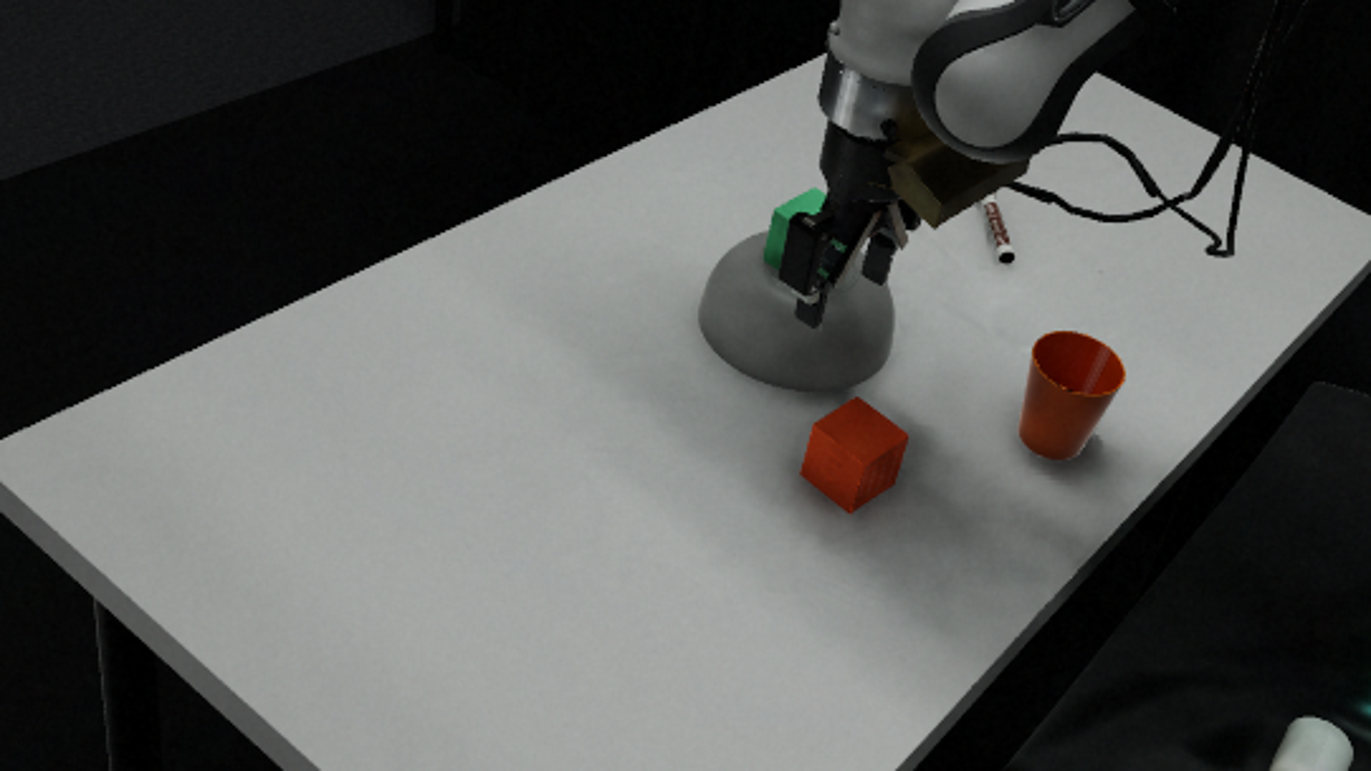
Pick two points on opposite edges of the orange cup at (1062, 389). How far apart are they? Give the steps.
Physical size ≈ 10.5 cm
Opposite edges: (1027, 446), (1094, 339)
Size in the image = √((1094 - 1027)² + (446 - 339)²) = 126 px
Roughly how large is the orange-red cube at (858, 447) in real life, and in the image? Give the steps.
Physical size ≈ 7.5 cm
Opposite edges: (823, 492), (885, 415)
Size in the image = √((885 - 823)² + (492 - 415)²) = 99 px
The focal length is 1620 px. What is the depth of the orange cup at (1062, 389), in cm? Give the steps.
Distance = focal length × physical size / size in the image = 1620 × 10.5 / 126 = 135.0 cm
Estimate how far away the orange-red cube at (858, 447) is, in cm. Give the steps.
Distance = focal length × physical size / size in the image = 1620 × 7.5 / 99 = 122.7 cm
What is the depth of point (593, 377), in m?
1.30
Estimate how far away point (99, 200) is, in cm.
250.4
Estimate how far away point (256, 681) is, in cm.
101.6
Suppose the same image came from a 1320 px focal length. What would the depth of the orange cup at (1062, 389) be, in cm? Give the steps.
Distance = focal length × physical size / size in the image = 1320 × 10.5 / 126 = 110.0 cm
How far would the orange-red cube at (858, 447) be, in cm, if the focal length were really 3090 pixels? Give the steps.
Distance = focal length × physical size / size in the image = 3090 × 7.5 / 99 = 234.1 cm
